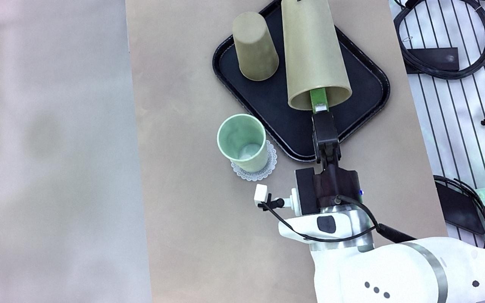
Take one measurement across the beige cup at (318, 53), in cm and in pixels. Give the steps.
True size ≈ 7.7 cm
Endpoints: (284, 55), (340, 52)
Size in the image = sqrt((340 - 284)^2 + (55 - 52)^2) = 56 px
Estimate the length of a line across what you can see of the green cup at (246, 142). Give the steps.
True size ≈ 8.6 cm
Endpoints: (218, 146), (266, 140)
Size in the image = sqrt((266 - 218)^2 + (146 - 140)^2) = 48 px
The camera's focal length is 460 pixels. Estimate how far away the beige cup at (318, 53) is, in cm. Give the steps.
Depth = focal length * true size / size in the image = 460 * 7.7 / 56 = 63.2 cm
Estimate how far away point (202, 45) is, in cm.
105.3
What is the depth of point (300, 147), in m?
0.957
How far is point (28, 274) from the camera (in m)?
1.935
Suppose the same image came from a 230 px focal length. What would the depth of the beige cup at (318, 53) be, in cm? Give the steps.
Depth = focal length * true size / size in the image = 230 * 7.7 / 56 = 31.6 cm
